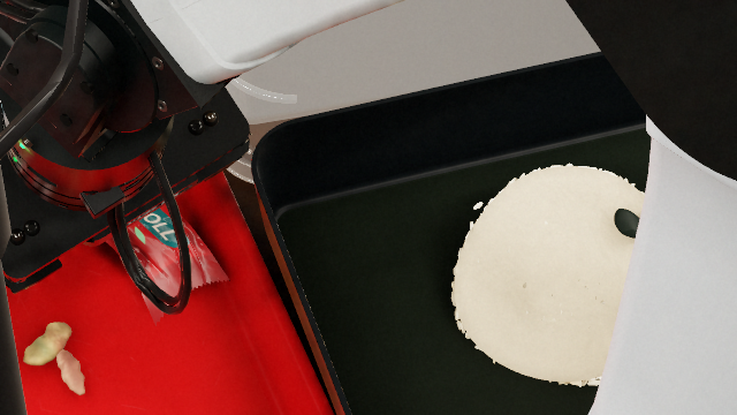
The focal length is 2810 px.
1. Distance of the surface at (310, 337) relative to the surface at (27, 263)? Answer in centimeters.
13.0cm
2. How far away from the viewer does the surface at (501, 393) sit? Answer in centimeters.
107.8cm
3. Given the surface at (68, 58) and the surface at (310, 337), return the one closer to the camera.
the surface at (68, 58)
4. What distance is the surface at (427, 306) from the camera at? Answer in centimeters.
110.3cm
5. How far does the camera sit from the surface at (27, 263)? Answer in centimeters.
98.6cm
